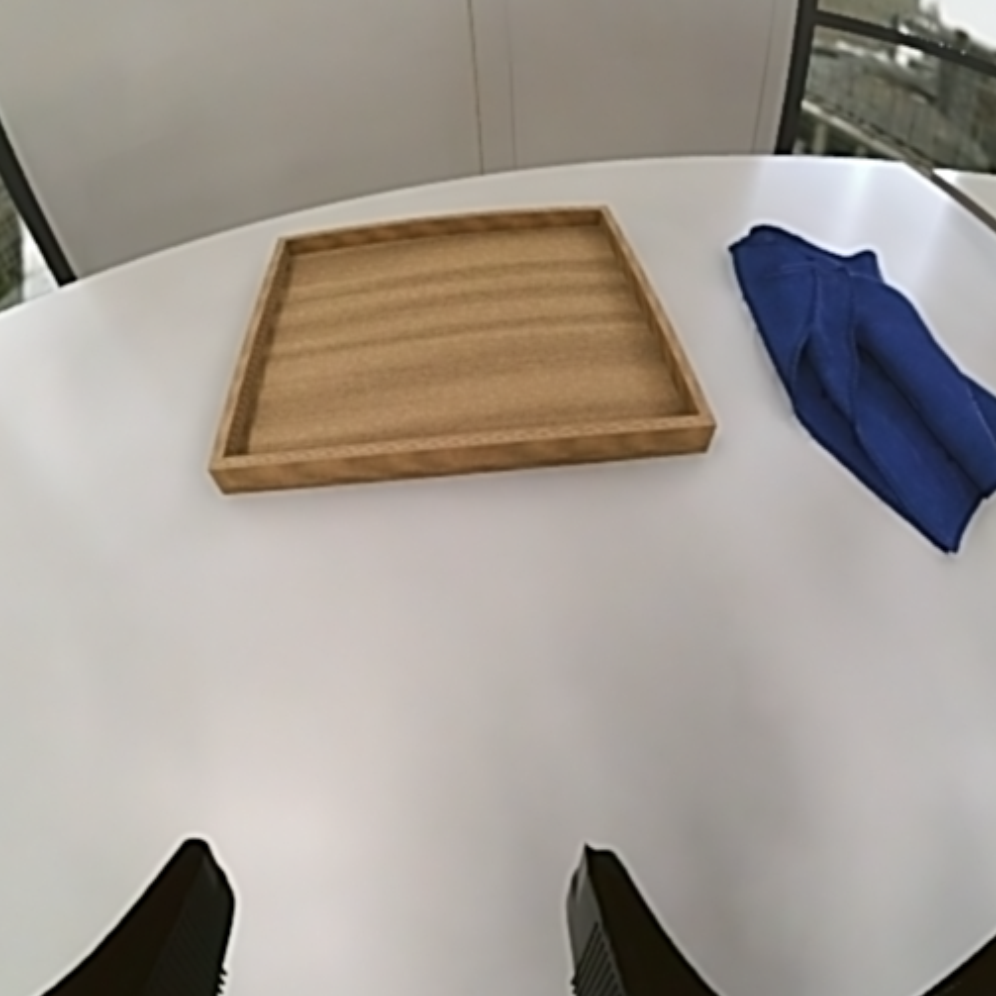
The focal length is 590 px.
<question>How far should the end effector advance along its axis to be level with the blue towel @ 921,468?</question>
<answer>210 mm</answer>
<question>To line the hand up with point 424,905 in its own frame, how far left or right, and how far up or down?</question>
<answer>right: 2 mm, then down: 131 mm</answer>
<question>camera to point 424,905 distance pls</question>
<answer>194 mm</answer>
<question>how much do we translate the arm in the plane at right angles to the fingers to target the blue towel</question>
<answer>right: 319 mm, then up: 15 mm</answer>
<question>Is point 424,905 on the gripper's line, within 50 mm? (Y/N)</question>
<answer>N</answer>
